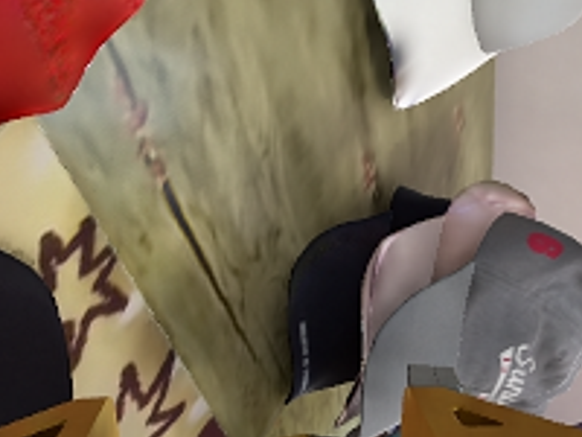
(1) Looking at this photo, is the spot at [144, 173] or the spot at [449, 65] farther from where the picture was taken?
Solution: The spot at [449, 65]
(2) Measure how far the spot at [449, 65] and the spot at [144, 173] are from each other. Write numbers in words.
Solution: Twenty-nine centimetres
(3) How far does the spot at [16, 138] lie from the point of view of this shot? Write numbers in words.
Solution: Twenty-six centimetres
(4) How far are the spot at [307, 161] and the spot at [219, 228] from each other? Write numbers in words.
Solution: Ten centimetres
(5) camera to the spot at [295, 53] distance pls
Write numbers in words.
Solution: Forty-two centimetres
